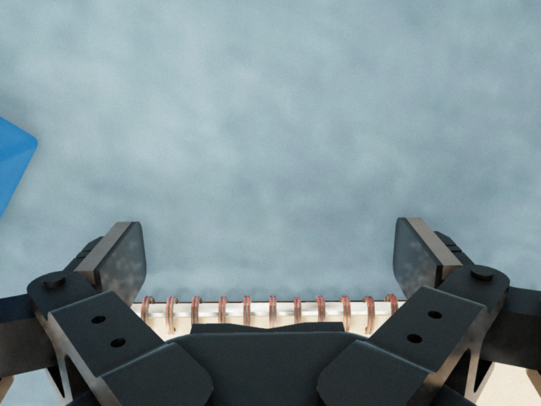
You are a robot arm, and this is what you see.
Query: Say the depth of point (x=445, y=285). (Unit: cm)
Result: 10.0 cm
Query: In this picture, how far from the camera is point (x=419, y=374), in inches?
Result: 2.5 in
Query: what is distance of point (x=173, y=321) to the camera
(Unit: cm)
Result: 15.1 cm
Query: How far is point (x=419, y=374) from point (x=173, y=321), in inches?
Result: 4.1 in
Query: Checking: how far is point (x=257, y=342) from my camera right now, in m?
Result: 0.083 m
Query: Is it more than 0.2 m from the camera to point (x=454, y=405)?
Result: no
